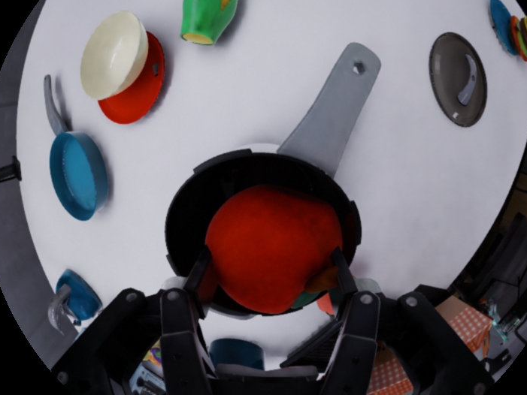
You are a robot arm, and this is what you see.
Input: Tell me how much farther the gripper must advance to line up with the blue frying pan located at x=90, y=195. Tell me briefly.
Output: Estimated 7.7 cm.
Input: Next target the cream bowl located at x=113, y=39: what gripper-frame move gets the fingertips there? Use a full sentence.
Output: Move 15.6 cm to the left, 17.2 cm up and 5.6 cm forward.
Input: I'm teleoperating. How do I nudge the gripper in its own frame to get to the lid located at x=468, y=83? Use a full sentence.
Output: Go 20.5 cm to the right, 13.5 cm up and 5.8 cm forward.
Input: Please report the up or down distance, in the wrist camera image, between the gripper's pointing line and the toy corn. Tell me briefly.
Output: 15.9 cm up in the wrist view.
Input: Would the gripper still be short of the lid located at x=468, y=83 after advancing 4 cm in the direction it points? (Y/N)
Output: Y.
